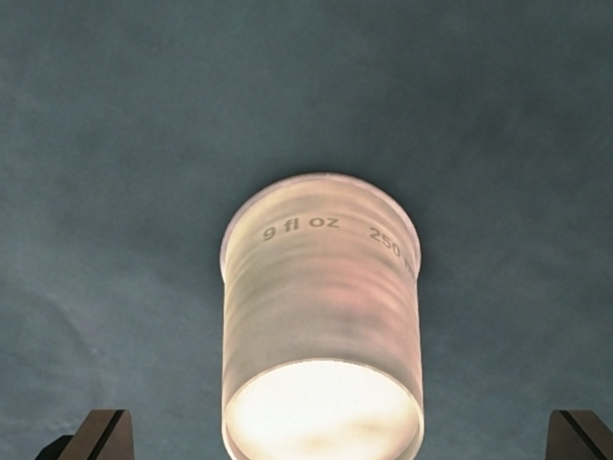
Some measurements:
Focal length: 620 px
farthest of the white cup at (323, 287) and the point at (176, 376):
The point at (176, 376)
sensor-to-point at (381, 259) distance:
7.4 inches
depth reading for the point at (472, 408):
10.7 inches
